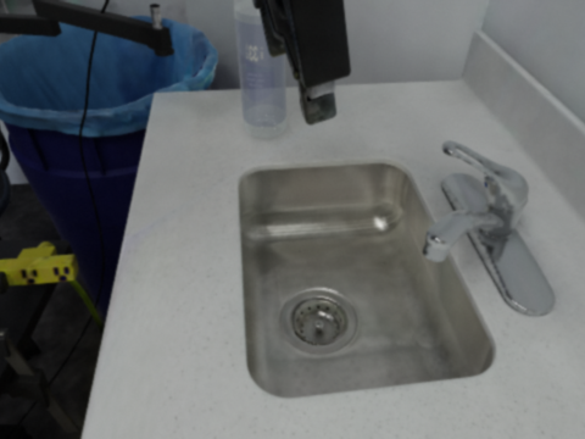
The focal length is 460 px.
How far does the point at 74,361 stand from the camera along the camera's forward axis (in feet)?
4.644

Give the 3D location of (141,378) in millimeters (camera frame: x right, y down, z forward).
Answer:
(-149, 157, 454)

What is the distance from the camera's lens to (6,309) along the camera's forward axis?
2.040 feet

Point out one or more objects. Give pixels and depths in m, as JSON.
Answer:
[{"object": "sink drain strainer", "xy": [319, 329], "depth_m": 0.695}, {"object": "faucet lever handle", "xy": [511, 200], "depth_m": 0.528}, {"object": "chrome faucet spout", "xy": [453, 232], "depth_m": 0.400}, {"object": "faucet base plate", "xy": [505, 255], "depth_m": 0.553}]

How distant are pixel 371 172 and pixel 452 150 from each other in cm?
27.3

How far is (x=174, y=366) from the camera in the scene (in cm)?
46.3

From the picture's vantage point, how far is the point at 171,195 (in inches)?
25.93

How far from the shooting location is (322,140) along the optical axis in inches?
30.16

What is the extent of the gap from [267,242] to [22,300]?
1.232 feet

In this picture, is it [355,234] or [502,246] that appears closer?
[502,246]

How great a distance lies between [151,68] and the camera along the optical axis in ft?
4.290

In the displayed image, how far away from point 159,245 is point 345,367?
0.300 metres

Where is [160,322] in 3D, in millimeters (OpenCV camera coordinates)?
(-145, 113, 501)

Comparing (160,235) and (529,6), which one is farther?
(529,6)

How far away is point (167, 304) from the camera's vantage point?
1.704 feet

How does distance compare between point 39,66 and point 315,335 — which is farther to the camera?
point 39,66

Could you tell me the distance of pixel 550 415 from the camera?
428mm

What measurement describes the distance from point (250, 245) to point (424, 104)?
1.388ft
